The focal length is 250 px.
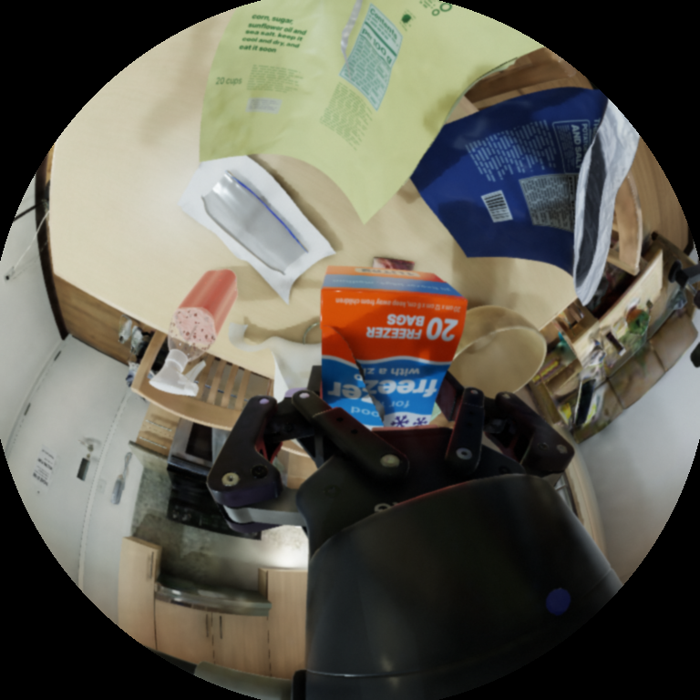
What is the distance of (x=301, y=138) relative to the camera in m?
0.205

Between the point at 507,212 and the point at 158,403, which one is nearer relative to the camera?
the point at 507,212

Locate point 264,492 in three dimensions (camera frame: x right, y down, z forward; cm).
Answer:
(-2.6, 4.4, 6.4)

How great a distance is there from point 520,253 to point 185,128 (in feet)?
1.773

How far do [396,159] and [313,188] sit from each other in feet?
0.680

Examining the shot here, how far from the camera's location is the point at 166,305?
454mm

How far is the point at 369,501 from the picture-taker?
0.205ft

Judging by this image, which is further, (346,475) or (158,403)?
(158,403)

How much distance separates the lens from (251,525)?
0.066m

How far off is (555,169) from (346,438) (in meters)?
0.302

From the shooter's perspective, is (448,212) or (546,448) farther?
(448,212)

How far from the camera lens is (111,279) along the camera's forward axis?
0.378 meters

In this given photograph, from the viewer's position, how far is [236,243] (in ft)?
1.211

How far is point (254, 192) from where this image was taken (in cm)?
31.4

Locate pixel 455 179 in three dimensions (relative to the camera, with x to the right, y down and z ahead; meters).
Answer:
(0.123, -0.200, 0.225)

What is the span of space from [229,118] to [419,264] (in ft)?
1.240

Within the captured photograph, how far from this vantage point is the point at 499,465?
0.073 m
